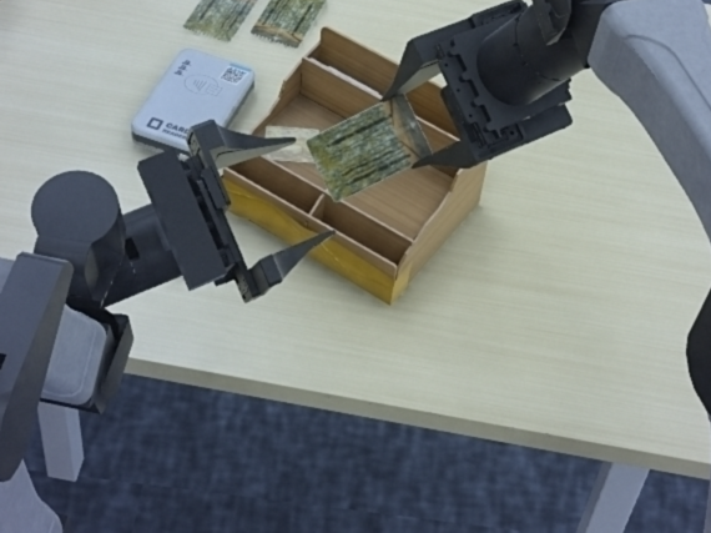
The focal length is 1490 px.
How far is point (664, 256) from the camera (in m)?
1.41
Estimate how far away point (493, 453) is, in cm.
211.9
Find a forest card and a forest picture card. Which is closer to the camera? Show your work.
Forest card: at (336, 152), depth ~ 114.7 cm
Forest picture card: at (273, 25), depth ~ 155.4 cm
Compare the depths: 114.7 < 155.4
Closer to the camera: forest card
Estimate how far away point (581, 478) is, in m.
2.11
